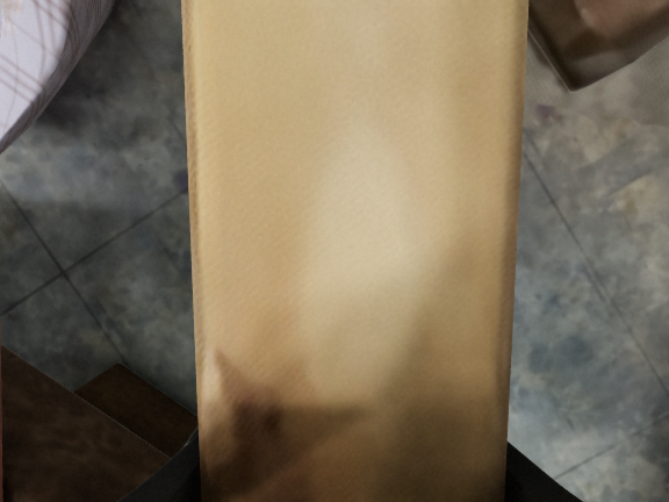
<question>Not the pixel distance, the real one: how far is pixel (416, 288) from pixel (13, 439)?</question>
<answer>approx 0.208 m</answer>
<question>Need depth of pixel (13, 439) from the camera.</question>
<answer>It's about 0.181 m away.</answer>
<question>What's the distance to pixel (361, 206) from the camera position?</question>
<answer>Its depth is about 0.063 m.</answer>
<question>Say the depth of pixel (351, 20).</question>
<answer>The camera is 0.060 m from pixel (351, 20).</answer>
<question>Looking at this photo, what's the depth of pixel (196, 465)?</question>
<answer>Maybe 0.074 m.</answer>
